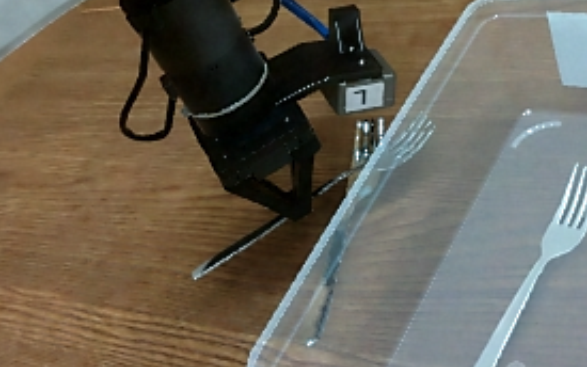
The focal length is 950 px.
Prompt: What is the depth value of the metal fork near (212, 263)?
(A) 109.1 cm
(B) 66.9 cm
Response: (B) 66.9 cm

Prompt: Is it the spot at (348, 41) or the spot at (105, 304) that's closer to the camera?
(A) the spot at (348, 41)
(B) the spot at (105, 304)
Response: (A) the spot at (348, 41)

Prompt: Please identify which of the spot at (363, 84) and the spot at (417, 41) is nearest the camera.
(A) the spot at (363, 84)
(B) the spot at (417, 41)
Response: (A) the spot at (363, 84)

Prompt: From this vantage point, how far off is the spot at (50, 173)?
(A) 89.1 cm
(B) 43.2 cm
Response: (A) 89.1 cm

Prompt: What is the depth value of the spot at (37, 120)?
(A) 167.7 cm
(B) 97.0 cm
Response: (B) 97.0 cm

Prompt: distance from camera to the spot at (39, 114)?
(A) 9.9 cm
(B) 97.7 cm
(C) 21.2 cm
(D) 45.6 cm
Response: (B) 97.7 cm

Prompt: Please estimate how far the spot at (348, 41) lies from the metal fork near (212, 263).
(A) 8.9 cm
(B) 18.2 cm
Response: (B) 18.2 cm

